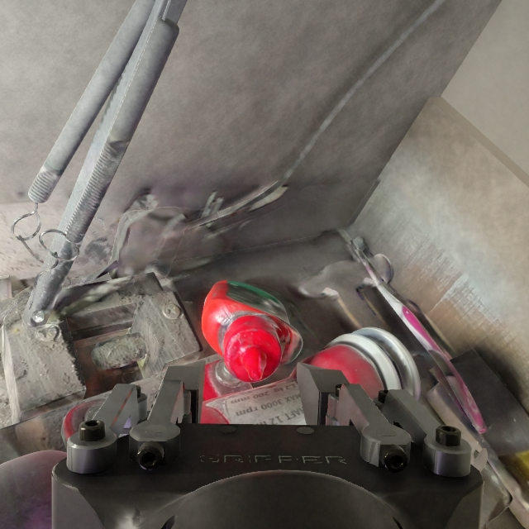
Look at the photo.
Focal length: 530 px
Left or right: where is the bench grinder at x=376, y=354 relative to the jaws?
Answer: Relative to the gripper, the bench grinder at x=376, y=354 is on the right.
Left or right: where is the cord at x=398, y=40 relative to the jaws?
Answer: Relative to the gripper, the cord at x=398, y=40 is on the right.
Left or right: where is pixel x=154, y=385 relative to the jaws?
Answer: Relative to the gripper, pixel x=154, y=385 is on the left.
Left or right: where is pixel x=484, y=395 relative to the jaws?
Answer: Relative to the gripper, pixel x=484, y=395 is on the right.
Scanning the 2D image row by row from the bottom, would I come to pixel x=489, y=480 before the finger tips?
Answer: Yes.
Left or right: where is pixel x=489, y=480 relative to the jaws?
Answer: Relative to the gripper, pixel x=489, y=480 is on the right.
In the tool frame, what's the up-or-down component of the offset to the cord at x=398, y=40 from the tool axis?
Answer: The gripper-frame vertical offset from the gripper line to the cord at x=398, y=40 comes out to 16.9cm up.
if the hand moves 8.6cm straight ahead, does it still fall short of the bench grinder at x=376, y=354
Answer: no
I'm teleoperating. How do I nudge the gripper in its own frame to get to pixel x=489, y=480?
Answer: Using the gripper's own axes, the move from the fingertips to pixel x=489, y=480 is 12.7cm right, 7.4cm down and 3.6cm forward.
